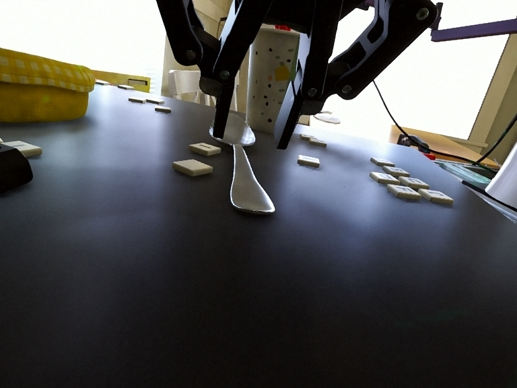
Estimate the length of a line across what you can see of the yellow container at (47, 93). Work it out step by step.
Physical size ~ 4.8 cm
Opposite edges: (47, 58), (47, 121)
Size in pixels = 121 - 58 = 63 px
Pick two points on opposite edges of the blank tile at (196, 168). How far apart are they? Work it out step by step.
Physical size ~ 2.5 cm
Opposite edges: (172, 168), (212, 168)
Size in pixels = 212 - 172 = 40 px
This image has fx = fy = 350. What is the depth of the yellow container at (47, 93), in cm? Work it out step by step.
Depth = focal length * physical size / size in pixels = 350 * 4.8 / 63 = 26.7 cm
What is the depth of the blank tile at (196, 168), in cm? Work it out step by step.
Depth = focal length * physical size / size in pixels = 350 * 2.5 / 40 = 21.9 cm
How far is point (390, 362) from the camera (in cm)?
9.8
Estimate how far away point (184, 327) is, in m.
0.097
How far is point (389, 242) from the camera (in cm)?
17.6
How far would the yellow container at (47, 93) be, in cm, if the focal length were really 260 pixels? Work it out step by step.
Depth = focal length * physical size / size in pixels = 260 * 4.8 / 63 = 19.8 cm
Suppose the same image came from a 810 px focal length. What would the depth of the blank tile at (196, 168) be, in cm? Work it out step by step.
Depth = focal length * physical size / size in pixels = 810 * 2.5 / 40 = 50.6 cm
